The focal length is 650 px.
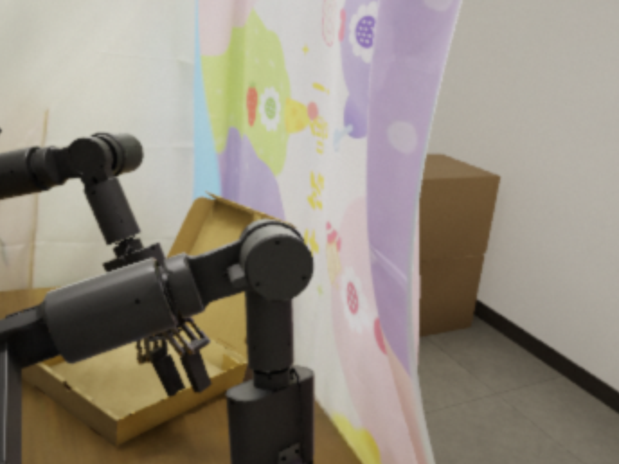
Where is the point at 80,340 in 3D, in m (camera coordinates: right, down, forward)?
(-0.187, 0.089, 0.574)

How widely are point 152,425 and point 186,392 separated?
0.212ft

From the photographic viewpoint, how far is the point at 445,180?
8.801 feet

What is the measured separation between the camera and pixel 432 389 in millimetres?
2535

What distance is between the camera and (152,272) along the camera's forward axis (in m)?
0.58

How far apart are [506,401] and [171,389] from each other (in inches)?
73.03

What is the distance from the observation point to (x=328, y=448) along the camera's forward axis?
98.6cm

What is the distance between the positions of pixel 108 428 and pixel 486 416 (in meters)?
1.75

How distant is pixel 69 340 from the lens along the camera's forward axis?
57.1 centimetres

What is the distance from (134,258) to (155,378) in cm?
30.2

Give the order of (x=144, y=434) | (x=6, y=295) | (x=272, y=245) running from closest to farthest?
(x=272, y=245) → (x=144, y=434) → (x=6, y=295)

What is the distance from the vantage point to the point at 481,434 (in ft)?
7.49

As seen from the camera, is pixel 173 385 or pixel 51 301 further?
pixel 173 385

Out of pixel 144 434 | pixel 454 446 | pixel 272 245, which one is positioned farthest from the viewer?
pixel 454 446

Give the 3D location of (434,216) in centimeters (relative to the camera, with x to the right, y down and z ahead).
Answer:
(53.4, -6.5, 272.1)

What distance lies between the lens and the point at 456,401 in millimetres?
2464

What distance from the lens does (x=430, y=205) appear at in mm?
2690

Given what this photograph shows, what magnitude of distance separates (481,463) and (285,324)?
1.73 m

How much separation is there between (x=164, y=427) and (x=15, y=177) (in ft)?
1.36

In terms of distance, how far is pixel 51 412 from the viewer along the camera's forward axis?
1027 mm

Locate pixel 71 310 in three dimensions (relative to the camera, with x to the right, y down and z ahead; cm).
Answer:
(-19.4, 6.4, 57.2)

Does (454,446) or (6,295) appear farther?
(454,446)

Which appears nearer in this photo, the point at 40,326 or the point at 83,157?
the point at 40,326
